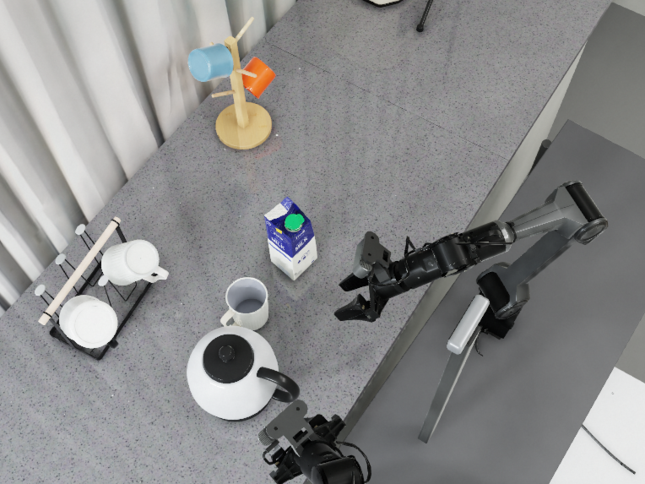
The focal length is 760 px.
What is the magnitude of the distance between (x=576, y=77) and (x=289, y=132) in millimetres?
1609

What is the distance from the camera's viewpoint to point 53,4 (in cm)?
130.4

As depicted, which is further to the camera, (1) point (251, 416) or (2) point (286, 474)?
(1) point (251, 416)

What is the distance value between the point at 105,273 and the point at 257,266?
31.7 cm

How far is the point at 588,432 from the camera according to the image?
1.536 metres

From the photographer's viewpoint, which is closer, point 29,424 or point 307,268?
point 29,424

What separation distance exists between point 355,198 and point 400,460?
58.1 cm

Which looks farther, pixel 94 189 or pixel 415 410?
pixel 94 189

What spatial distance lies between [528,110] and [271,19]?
699 millimetres

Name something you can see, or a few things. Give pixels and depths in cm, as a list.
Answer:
- wooden mug tree (252, 122): 181.3 cm
- white cup (247, 314): 148.3 cm
- white mug (89, 318): 142.6 cm
- black wire cup rack (49, 313): 139.9 cm
- kettle (243, 391): 136.1 cm

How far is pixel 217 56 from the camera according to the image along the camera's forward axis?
1543mm

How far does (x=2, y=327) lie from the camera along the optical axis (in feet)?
5.181

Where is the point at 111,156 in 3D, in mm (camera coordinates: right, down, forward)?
(-466, -188, 1675)

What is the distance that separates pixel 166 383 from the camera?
59.78 inches

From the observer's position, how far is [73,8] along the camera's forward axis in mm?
1350

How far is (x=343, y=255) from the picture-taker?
165.4 centimetres

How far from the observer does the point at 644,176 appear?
1.832 m

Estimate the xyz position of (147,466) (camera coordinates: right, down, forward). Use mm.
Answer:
(-332, 425, 1440)
